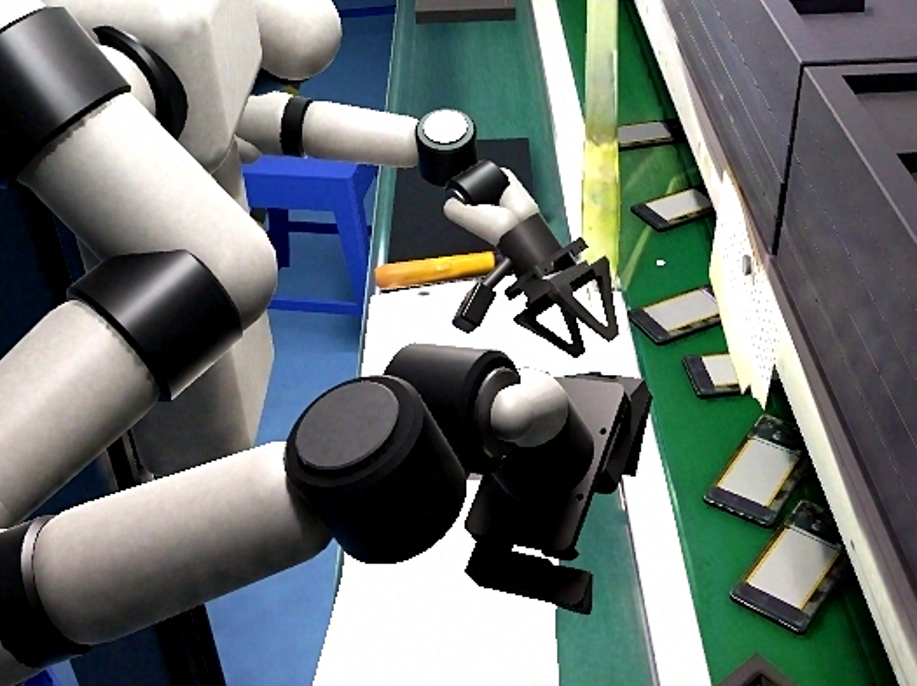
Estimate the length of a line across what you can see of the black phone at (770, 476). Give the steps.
True size ≈ 7.8 cm
Opposite edges: (733, 453), (794, 491)
Size in pixels = √((794 − 733)² + (491 − 453)²) = 72 px
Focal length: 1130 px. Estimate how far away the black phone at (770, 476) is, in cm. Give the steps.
Distance = focal length × true size ÷ size in pixels = 1130 × 7.8 ÷ 72 = 122.4 cm
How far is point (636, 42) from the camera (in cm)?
219.5
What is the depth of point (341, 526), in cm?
46.3
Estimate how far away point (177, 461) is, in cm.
90.6
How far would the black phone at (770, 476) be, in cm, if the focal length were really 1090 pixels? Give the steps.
Distance = focal length × true size ÷ size in pixels = 1090 × 7.8 ÷ 72 = 118.1 cm
